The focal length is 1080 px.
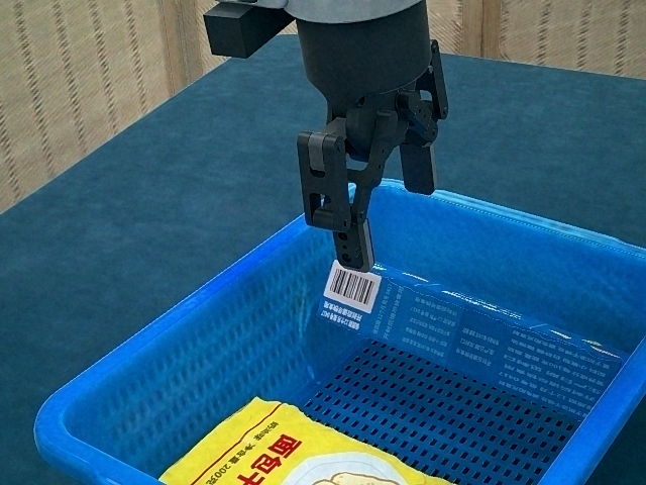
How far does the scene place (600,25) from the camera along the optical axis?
1397mm

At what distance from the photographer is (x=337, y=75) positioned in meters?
0.601

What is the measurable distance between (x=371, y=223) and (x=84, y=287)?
0.821 feet

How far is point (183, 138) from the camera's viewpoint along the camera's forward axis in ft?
3.654

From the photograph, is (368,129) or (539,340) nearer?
(368,129)

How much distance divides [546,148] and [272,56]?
0.396m

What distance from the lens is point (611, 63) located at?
1423mm

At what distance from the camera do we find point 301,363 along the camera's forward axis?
0.741 meters

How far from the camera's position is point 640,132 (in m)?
1.089

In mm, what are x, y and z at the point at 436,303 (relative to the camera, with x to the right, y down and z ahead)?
(74, 40, 700)

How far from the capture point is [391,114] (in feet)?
2.058

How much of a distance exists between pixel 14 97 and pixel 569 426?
3.357 ft

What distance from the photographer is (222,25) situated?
61.3cm

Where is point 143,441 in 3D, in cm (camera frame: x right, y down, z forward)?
(-10.5, 11.6, 62.9)

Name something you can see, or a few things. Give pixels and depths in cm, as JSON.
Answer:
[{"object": "blue box", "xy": [587, 367], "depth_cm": 66.1}]

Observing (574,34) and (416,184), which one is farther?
(574,34)

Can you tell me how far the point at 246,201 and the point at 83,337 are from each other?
236 mm

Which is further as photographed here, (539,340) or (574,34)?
(574,34)
